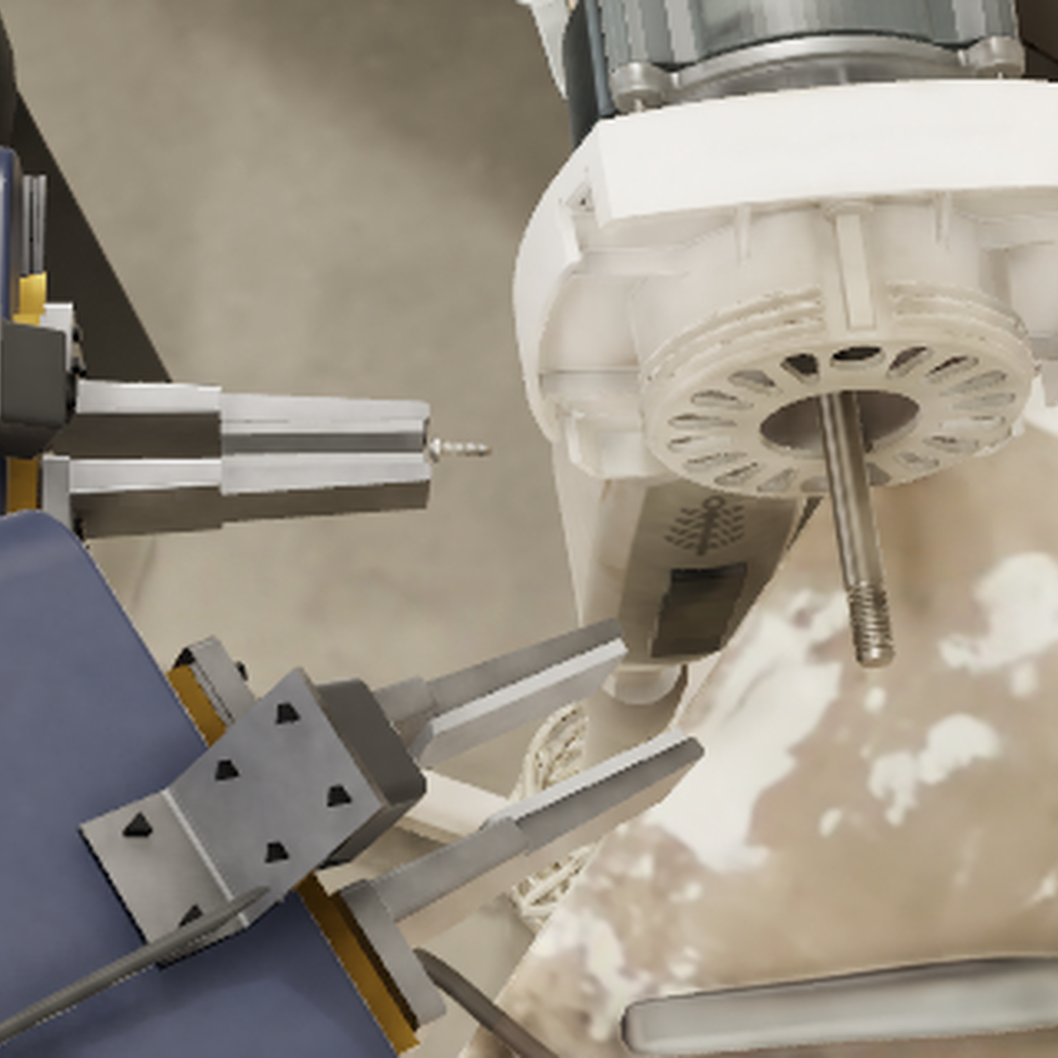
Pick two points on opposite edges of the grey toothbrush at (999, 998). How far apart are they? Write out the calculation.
Real span ≈ 1.7 cm
Edges: (996, 955), (1002, 1031)
Span in the image = √((1002 − 996)² + (1031 − 955)²) = 76 px
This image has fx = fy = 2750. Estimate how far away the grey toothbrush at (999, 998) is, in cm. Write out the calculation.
Depth = focal length × real span / span in the image = 2750 × 1.7 / 76 = 61.5 cm
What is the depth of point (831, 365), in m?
0.520
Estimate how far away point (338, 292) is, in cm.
160.9
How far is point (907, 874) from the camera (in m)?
0.647
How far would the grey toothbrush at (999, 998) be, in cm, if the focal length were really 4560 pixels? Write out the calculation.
Depth = focal length × real span / span in the image = 4560 × 1.7 / 76 = 102.0 cm
